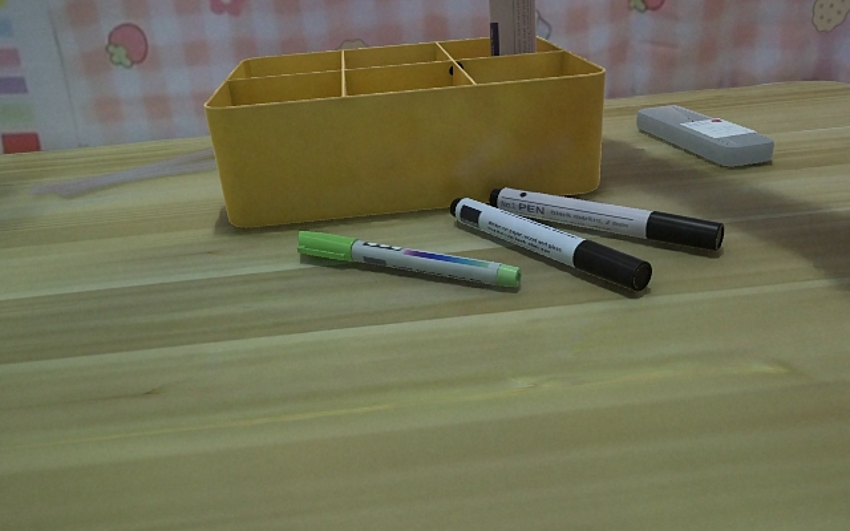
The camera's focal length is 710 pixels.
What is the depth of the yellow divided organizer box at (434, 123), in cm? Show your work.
Real size ≈ 25.2 cm
Edge pixels: (212, 146), (604, 107)
Size in pixels = √((604 − 212)² + (146 − 107)²) = 394 px
Distance = focal length × real size ÷ size in pixels = 710 × 25.2 ÷ 394 = 45.4 cm
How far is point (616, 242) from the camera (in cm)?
41.4
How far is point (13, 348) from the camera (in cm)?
34.8
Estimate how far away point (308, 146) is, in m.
0.453
